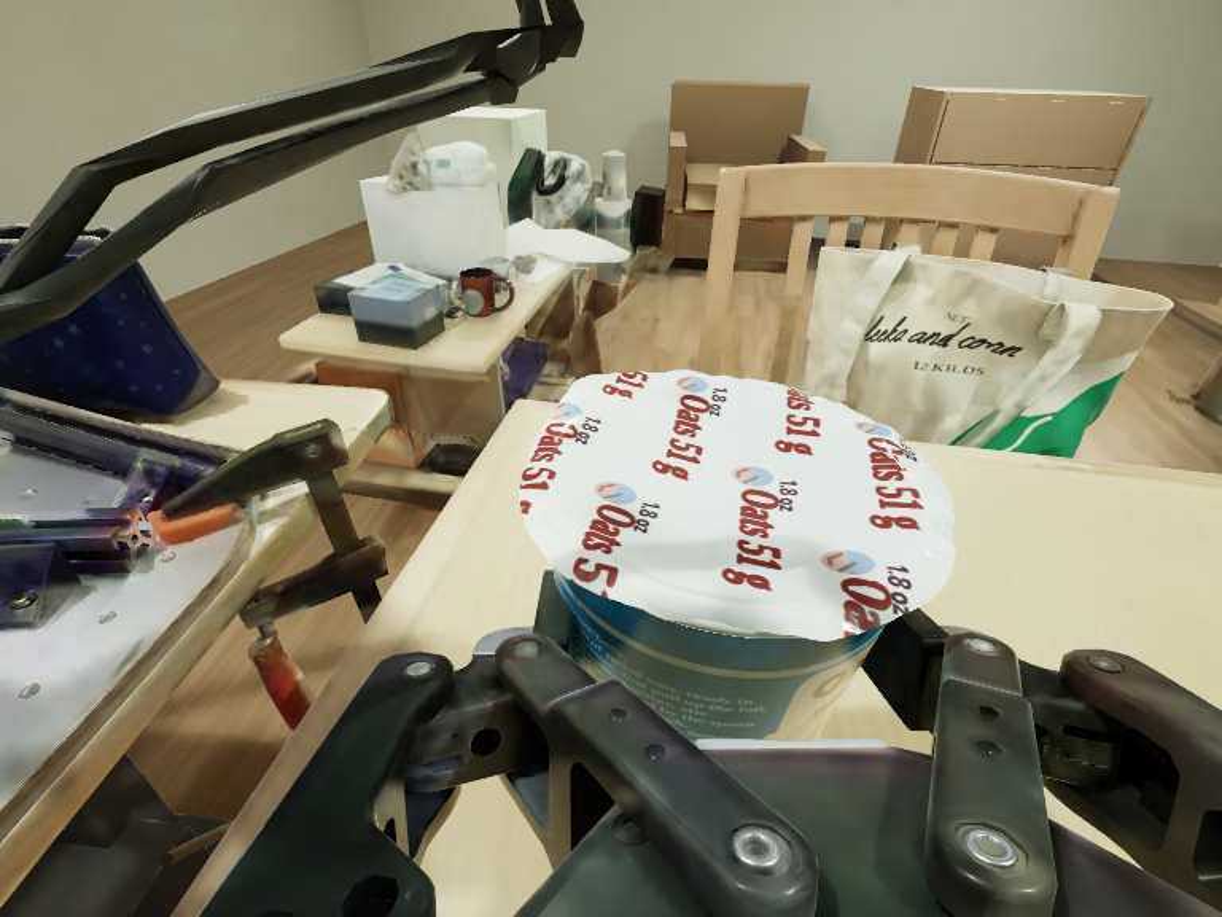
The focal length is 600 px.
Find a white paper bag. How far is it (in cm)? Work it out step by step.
Pixel: (438, 226)
Endpoints: (366, 210), (499, 198)
Apparent span = sqrt((499 - 366)^2 + (210 - 198)^2) = 134 px
Real span ≈ 37.5 cm
Distance from the camera = focal length * real span / apparent span = 600 * 37.5 / 134 = 167.9 cm
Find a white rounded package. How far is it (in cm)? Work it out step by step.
Pixel: (460, 166)
Endpoints: (428, 164), (496, 164)
Apparent span = 496 - 428 = 68 px
Real span ≈ 17.4 cm
Distance from the camera = focal length * real span / apparent span = 600 * 17.4 / 68 = 153.5 cm
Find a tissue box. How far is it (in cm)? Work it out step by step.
Pixel: (396, 308)
Endpoints: (350, 307), (443, 319)
Apparent span = sqrt((443 - 350)^2 + (319 - 307)^2) = 94 px
Real span ≈ 19.2 cm
Distance from the camera = focal length * real span / apparent span = 600 * 19.2 / 94 = 122.6 cm
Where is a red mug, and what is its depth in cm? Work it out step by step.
Pixel: (476, 298)
Endpoints: (463, 295), (513, 287)
Apparent span = sqrt((513 - 463)^2 + (295 - 287)^2) = 51 px
Real span ≈ 12.3 cm
Distance from the camera = focal length * real span / apparent span = 600 * 12.3 / 51 = 144.7 cm
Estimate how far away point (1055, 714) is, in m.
0.107
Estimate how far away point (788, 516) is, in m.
0.131
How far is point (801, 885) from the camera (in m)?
0.060
